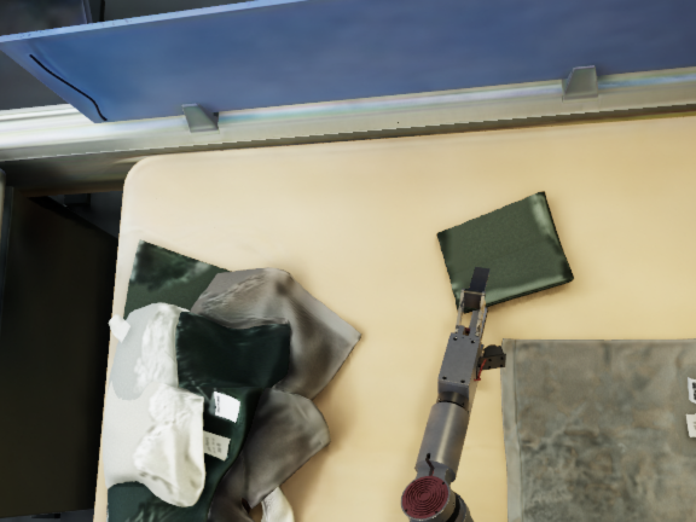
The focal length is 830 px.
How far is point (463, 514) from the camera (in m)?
0.98
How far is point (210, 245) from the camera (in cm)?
138.7
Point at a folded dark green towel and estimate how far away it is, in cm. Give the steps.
Location: (531, 239)
Edges: (447, 273), (558, 236)
Size in pixels = sqrt((558 - 447)^2 + (273 - 236)^2) = 117 px
Actual size: about 16.9 cm
Distance from the camera = focal length * actual size / size in pixels = 830 * 16.9 / 117 = 119.9 cm
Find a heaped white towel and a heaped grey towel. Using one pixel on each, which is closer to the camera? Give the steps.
Heaped white towel: pixel (172, 442), depth: about 116.2 cm
Heaped grey towel: pixel (331, 335), depth: about 128.9 cm
Depths: 116.2 < 128.9
Answer: heaped white towel
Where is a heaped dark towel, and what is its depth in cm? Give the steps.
Location: (199, 348)
Edges: (175, 349), (289, 358)
Size in pixels = sqrt((289 - 175)^2 + (358 - 349)^2) = 114 px
Actual size: about 17.2 cm
Distance from the camera = focal length * actual size / size in pixels = 830 * 17.2 / 114 = 125.2 cm
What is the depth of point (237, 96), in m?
1.28
